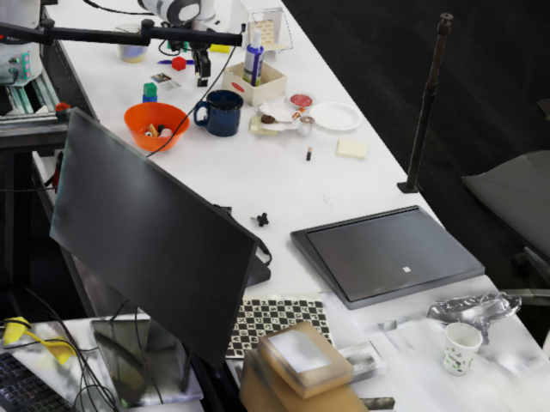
What distance separates the screen at (207, 266) from the camera?
10.1 ft.
Compute the depth of the paper cup at (461, 347) in camera coordinates.
11.3 ft.
Camera distance of the white plate at (325, 113)?
14.4 ft.
Along the viewing direction, how far away is the small carton at (293, 348)?
10.7 ft.
